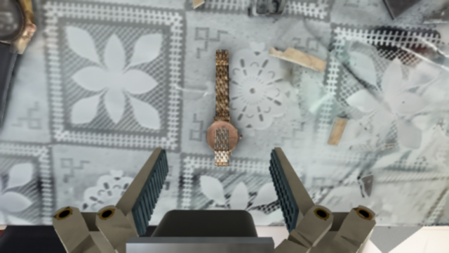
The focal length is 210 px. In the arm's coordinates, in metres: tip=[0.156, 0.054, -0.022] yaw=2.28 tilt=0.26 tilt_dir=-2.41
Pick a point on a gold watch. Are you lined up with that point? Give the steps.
Gold watch: pixel (222, 137)
Spot straight below the gripper: (219, 142)
Offset right in the image ≈ 0.003 m
Offset up in the image ≈ 0.004 m
Image right, in the arm's axes = (cos(yaw), sin(yaw)) = (cos(2.28), sin(2.28)) = (-0.651, 0.759)
Image up, in the arm's axes = (-sin(yaw), cos(yaw)) = (-0.759, -0.651)
Move = offset right · image right + offset up · image up = 0.003 · (-0.651, 0.759) + 0.004 · (-0.759, -0.651) = (-0.005, 0.000) m
Target = tip + move = (0.156, 0.054) + (-0.005, 0.000) = (0.151, 0.054) m
Length of the move = √((-0.005)² + 0.000²) = 0.005 m
Lined up (within 0.02 m)? 0.005 < 0.02, so yes
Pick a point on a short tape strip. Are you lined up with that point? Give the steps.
Short tape strip: pixel (339, 126)
Spot straight below the gripper: (219, 142)
Offset right in the image ≈ 0.123 m
Offset up in the image ≈ 0.009 m
Image right, in the arm's axes = (cos(yaw), sin(yaw)) = (cos(2.28), sin(2.28)) = (-0.651, 0.759)
Image up, in the arm's axes = (-sin(yaw), cos(yaw)) = (-0.759, -0.651)
Move = offset right · image right + offset up · image up = 0.123 · (-0.651, 0.759) + 0.009 · (-0.759, -0.651) = (-0.087, 0.087) m
Target = tip + move = (0.156, 0.054) + (-0.087, 0.087) = (0.069, 0.141) m
Length of the move = √((-0.087)² + 0.087²) = 0.123 m
Lined up (within 0.02 m)? 0.123 ≥ 0.02, so no
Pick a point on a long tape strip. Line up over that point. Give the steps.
Long tape strip: pixel (299, 58)
Spot straight below the gripper: (219, 142)
Offset right in the image ≈ 0.077 m
Offset up in the image ≈ 0.075 m
Image right, in the arm's axes = (cos(yaw), sin(yaw)) = (cos(2.28), sin(2.28)) = (-0.651, 0.759)
Image up, in the arm's axes = (-sin(yaw), cos(yaw)) = (-0.759, -0.651)
Move = offset right · image right + offset up · image up = 0.077 · (-0.651, 0.759) + 0.075 · (-0.759, -0.651) = (-0.107, 0.010) m
Target = tip + move = (0.156, 0.054) + (-0.107, 0.010) = (0.049, 0.064) m
Length of the move = √((-0.107)² + 0.010²) = 0.107 m
Lined up before moving (within 0.02 m)? 0.107 ≥ 0.02, so no
